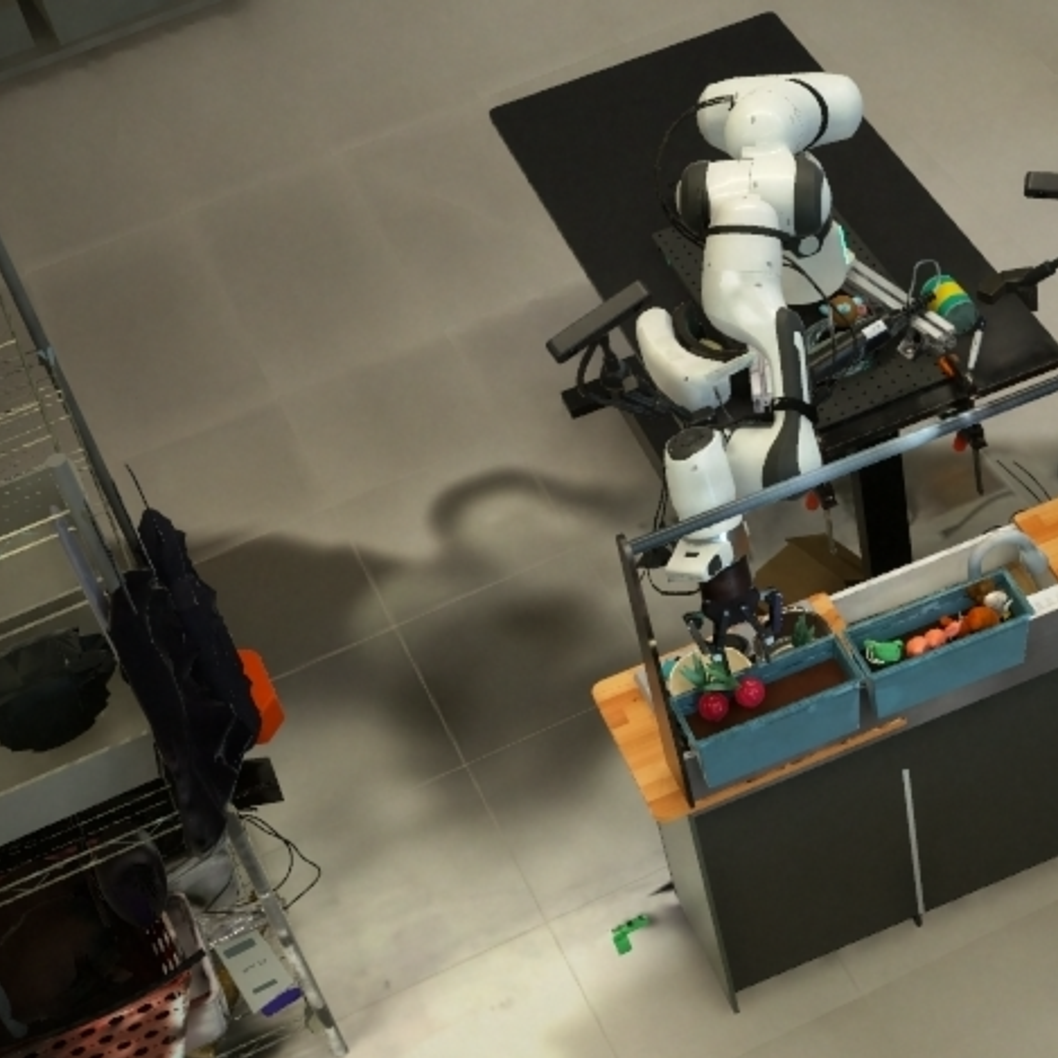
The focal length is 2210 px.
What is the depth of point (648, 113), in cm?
416.6
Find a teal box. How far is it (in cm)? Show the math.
Location: (826, 677)
Edge pixels: (688, 744), (861, 674)
Apparent span = sqrt((861 - 688)^2 + (744 - 674)^2) = 187 px
Physical span: about 26.4 cm
Depth = focal length * physical span / apparent span = 2210 * 26.4 / 187 = 312.0 cm
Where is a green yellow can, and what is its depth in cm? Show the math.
Location: (950, 305)
Edge pixels: (929, 281), (970, 327)
Apparent span = sqrt((970 - 929)^2 + (327 - 281)^2) = 62 px
Physical span: about 10.0 cm
Depth = focal length * physical span / apparent span = 2210 * 10.0 / 62 = 356.5 cm
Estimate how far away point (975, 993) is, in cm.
356.6
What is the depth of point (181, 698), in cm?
296.0
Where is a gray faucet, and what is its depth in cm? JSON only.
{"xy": [993, 540], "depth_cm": 317.3}
